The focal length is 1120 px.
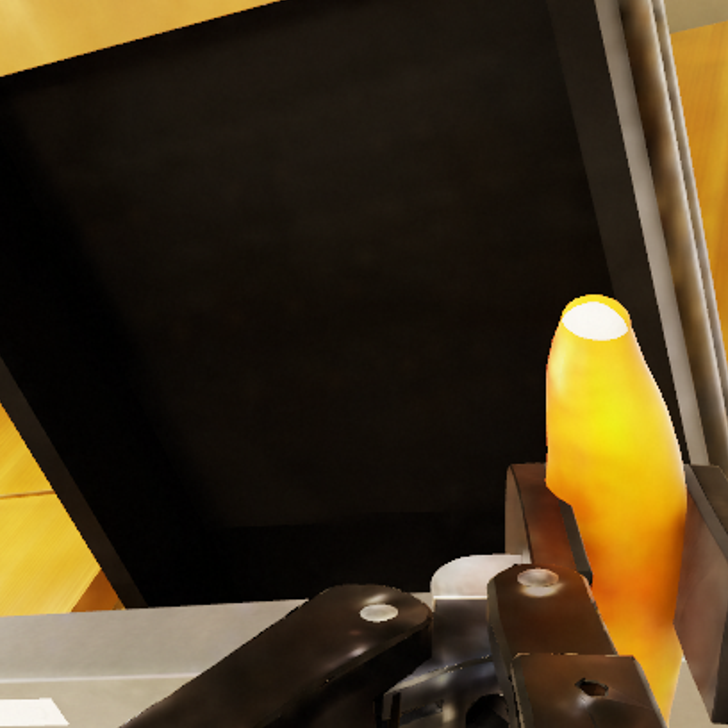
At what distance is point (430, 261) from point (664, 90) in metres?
0.111

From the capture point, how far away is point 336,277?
1.410 ft

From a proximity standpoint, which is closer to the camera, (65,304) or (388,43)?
(388,43)

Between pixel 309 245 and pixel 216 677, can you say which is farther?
pixel 309 245

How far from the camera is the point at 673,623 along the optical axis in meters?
0.157

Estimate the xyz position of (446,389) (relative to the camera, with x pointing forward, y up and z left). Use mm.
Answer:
(441, -10, -33)

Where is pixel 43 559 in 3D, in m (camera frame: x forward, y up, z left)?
(0.541, -0.093, 0.152)

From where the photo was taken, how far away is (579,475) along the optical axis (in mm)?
143

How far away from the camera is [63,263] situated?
46.4cm

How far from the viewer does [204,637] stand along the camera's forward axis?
15.90 inches

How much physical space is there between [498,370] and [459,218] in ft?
0.205

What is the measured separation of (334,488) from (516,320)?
121 millimetres

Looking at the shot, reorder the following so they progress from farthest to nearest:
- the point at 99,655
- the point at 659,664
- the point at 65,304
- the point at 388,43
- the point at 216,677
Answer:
the point at 65,304 → the point at 99,655 → the point at 388,43 → the point at 659,664 → the point at 216,677

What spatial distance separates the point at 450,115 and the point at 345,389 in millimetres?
124

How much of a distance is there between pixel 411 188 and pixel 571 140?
5.9 centimetres

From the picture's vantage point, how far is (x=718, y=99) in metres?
0.785

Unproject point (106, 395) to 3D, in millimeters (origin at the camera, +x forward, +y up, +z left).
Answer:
(475, -14, 106)

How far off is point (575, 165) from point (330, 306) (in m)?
0.111

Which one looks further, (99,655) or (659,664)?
(99,655)

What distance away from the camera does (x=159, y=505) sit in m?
0.496

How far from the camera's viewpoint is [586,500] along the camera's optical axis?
0.472ft

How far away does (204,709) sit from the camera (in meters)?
0.099

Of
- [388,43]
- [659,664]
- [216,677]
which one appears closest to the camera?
[216,677]
